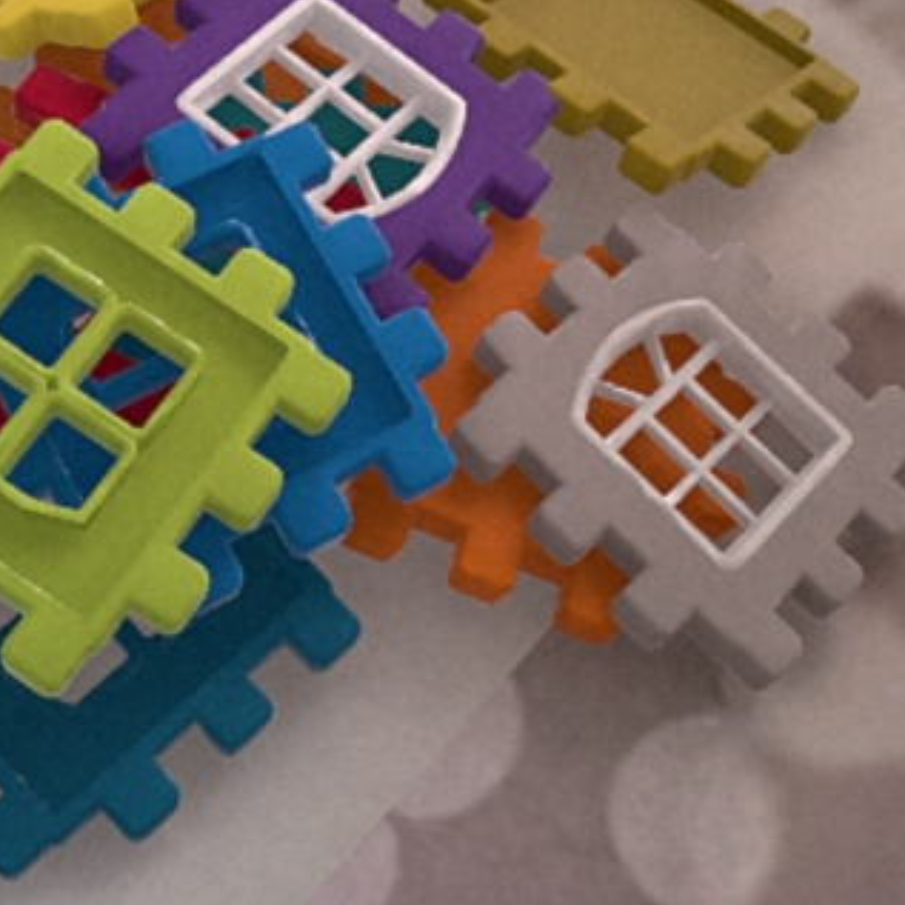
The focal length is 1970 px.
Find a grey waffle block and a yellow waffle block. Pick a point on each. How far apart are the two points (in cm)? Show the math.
Grey waffle block: pixel (501, 421), depth: about 24.3 cm
Yellow waffle block: pixel (618, 21), depth: about 29.9 cm
Gap in the image plane: about 5.8 cm
Depth gap = 29.9 - 24.3 = 5.6 cm
Straight-line distance = sqrt(gap in the image plane^2 + depth gap^2) = sqrt(5.8^2 + 5.6^2) = 8.1 cm
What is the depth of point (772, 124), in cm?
28.7
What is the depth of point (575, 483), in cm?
24.2
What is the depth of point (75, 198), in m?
0.23
